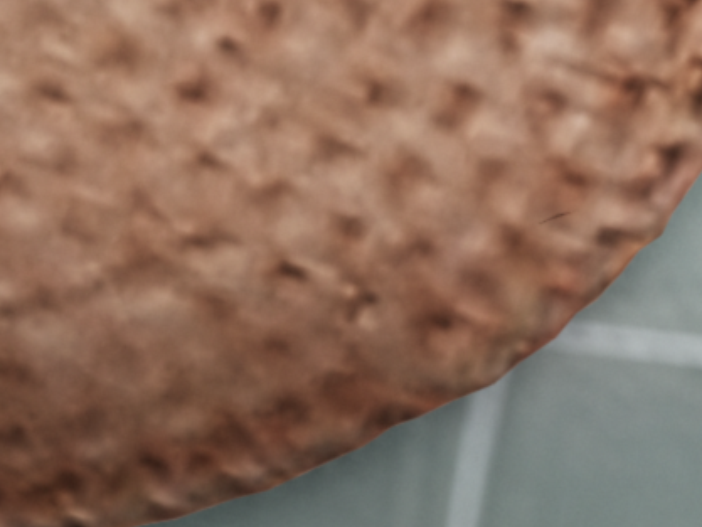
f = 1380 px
| distance camera to pixel (409, 86) (centimeters) | 10.4 |
| pixel (302, 21) camera range (centimeters) | 10.3 |
| distance between pixel (179, 484) and pixel (27, 494) (centimeters) | 1.3 |
